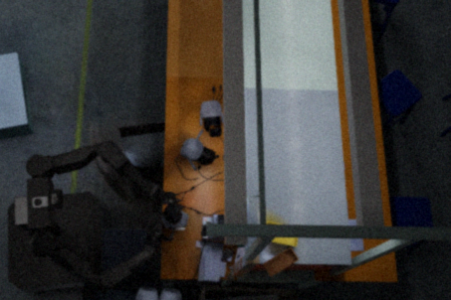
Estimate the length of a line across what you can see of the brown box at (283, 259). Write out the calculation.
Real size: about 15.9 cm
Edge pixels: (266, 270), (295, 253)
Apparent size = sqrt((295 - 266)^2 + (270 - 253)^2) = 34 px
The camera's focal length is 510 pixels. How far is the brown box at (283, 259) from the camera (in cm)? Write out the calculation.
Distance = focal length * real size / apparent size = 510 * 15.9 / 34 = 238.5 cm
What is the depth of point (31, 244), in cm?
252.8
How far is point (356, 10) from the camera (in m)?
2.163
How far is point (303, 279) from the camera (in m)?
2.877
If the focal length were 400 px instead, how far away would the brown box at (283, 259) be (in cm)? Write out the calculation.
Distance = focal length * real size / apparent size = 400 * 15.9 / 34 = 187.1 cm
